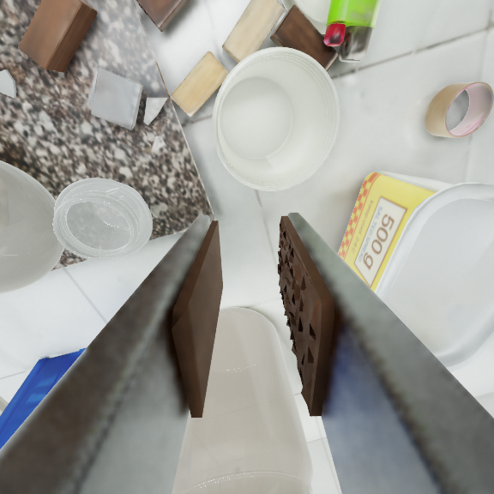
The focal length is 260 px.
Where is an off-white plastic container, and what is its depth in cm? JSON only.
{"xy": [283, 117], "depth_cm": 16.1}
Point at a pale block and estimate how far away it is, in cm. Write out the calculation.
Pixel: (184, 94)
Edges: (179, 106), (219, 62)
Size in the image = sqrt((219 - 179)^2 + (106 - 62)^2) = 59 px
Actual size: about 3.0 cm
Distance from the camera = focal length * actual size / size in the image = 260 * 3.0 / 59 = 13.2 cm
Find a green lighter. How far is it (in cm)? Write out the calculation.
Pixel: (360, 16)
Edges: (325, 24), (372, 32)
Size in the image = sqrt((372 - 325)^2 + (32 - 24)^2) = 48 px
Actual size: about 2.3 cm
Distance from the camera = focal length * actual size / size in the image = 260 * 2.3 / 48 = 12.5 cm
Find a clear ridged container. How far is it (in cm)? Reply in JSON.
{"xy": [93, 218], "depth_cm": 16.0}
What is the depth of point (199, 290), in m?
0.05
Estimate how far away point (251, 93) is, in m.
0.15
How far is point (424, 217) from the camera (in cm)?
11.4
